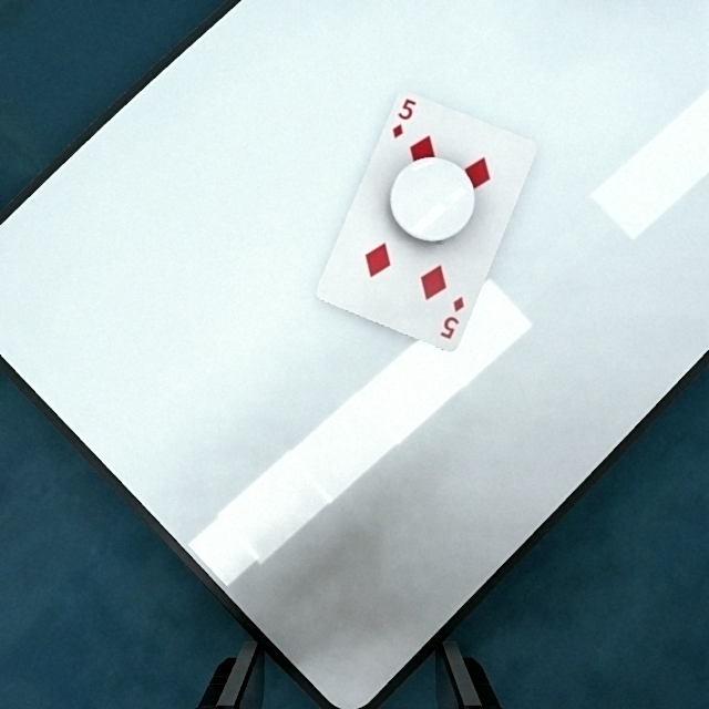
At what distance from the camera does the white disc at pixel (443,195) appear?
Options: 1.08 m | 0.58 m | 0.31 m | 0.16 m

0.16 m

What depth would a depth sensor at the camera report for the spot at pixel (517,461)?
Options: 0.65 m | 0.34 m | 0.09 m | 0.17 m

0.17 m

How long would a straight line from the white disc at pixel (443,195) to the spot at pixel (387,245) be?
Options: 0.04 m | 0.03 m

0.03 m

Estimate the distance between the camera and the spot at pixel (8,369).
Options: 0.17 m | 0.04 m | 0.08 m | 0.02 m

0.17 m

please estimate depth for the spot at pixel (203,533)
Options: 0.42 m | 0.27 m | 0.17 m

0.17 m

